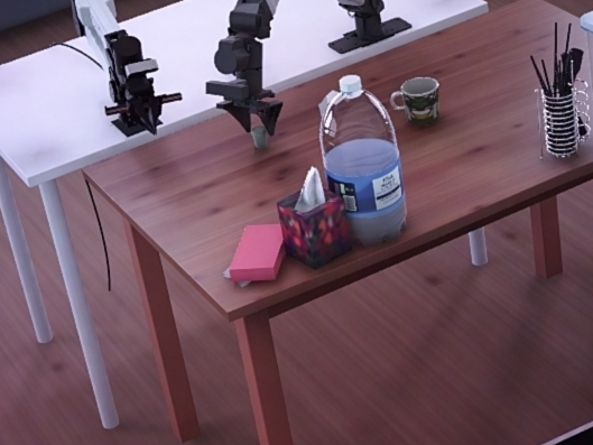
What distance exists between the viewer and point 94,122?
382.5 centimetres

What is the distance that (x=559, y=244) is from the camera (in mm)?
4333

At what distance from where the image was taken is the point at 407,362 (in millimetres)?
4147

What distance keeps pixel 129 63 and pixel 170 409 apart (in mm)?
888

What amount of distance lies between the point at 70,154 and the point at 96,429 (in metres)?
0.77

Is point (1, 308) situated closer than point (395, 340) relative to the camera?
No

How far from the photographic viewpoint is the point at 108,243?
4.85 metres

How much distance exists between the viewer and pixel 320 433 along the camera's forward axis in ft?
13.00

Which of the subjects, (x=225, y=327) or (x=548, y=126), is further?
(x=225, y=327)

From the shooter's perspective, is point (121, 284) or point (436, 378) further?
point (121, 284)

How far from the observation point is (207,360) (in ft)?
14.05

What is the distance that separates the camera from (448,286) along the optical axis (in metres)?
4.40

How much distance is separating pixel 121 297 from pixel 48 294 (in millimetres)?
222

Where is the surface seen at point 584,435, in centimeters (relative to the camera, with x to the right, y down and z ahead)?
(62.5, 46.2, 366.5)

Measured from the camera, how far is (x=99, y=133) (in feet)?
12.38

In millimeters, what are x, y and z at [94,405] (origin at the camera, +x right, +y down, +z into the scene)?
(-503, 455, 4192)

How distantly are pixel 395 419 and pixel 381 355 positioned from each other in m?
0.26
